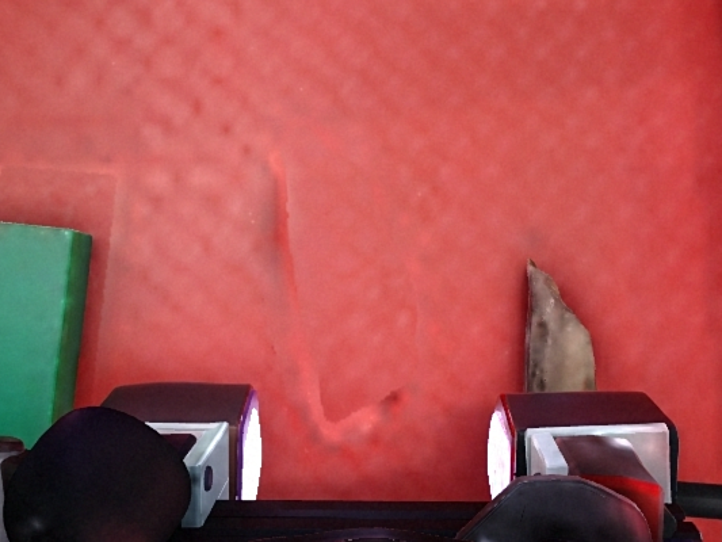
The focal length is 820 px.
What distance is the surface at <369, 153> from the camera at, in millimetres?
208
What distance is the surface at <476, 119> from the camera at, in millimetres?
208
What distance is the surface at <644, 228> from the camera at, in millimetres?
206
